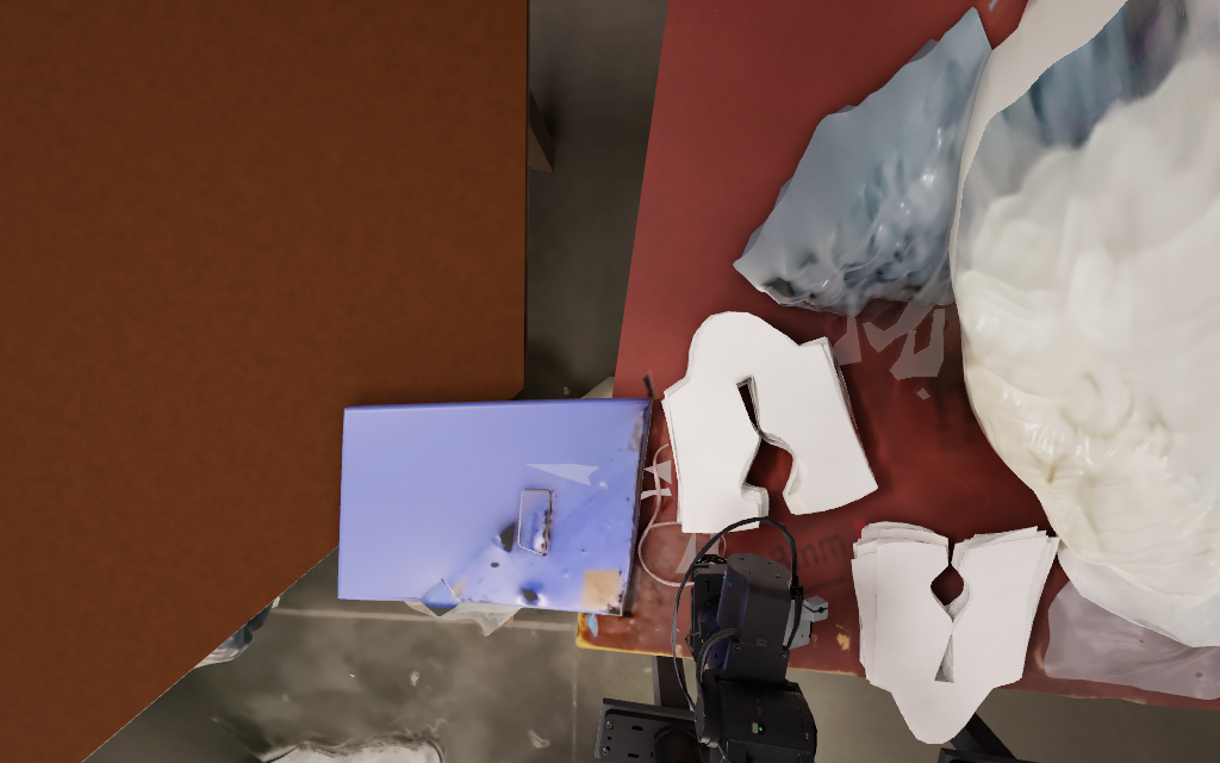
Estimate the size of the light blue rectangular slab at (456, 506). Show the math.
Actual span ≈ 38.3 cm
Edge pixels: (340, 506), (639, 506)
Span in the image = 639 - 340 = 299 px
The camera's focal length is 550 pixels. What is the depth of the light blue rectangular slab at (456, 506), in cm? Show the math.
Depth = focal length × actual span / span in the image = 550 × 38.3 / 299 = 70.5 cm
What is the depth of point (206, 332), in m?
0.705
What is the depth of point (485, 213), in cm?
67.8
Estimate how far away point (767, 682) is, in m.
0.461
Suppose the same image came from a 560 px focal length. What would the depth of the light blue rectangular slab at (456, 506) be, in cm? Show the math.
Depth = focal length × actual span / span in the image = 560 × 38.3 / 299 = 71.7 cm
